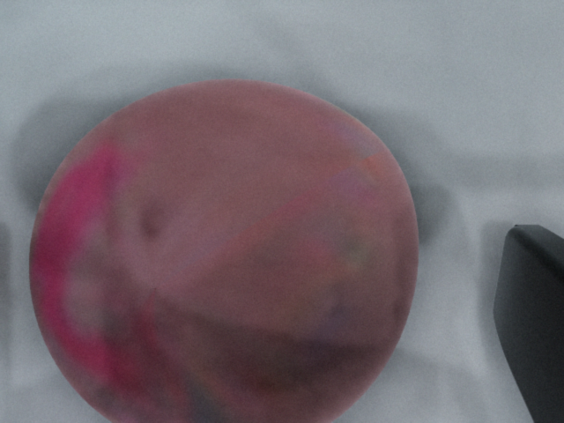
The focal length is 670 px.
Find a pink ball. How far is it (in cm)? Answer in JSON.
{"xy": [243, 243], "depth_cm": 9.2}
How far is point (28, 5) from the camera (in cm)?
14.3
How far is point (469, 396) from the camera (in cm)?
14.4
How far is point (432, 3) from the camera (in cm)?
14.5
